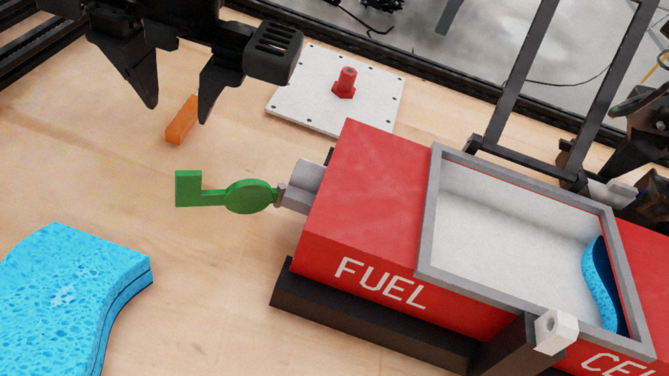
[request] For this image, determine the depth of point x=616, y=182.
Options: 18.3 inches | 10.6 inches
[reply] 18.3 inches
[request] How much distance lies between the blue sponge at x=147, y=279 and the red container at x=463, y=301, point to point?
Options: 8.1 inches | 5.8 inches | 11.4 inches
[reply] 8.1 inches
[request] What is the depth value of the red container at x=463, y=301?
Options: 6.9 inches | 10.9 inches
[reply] 10.9 inches
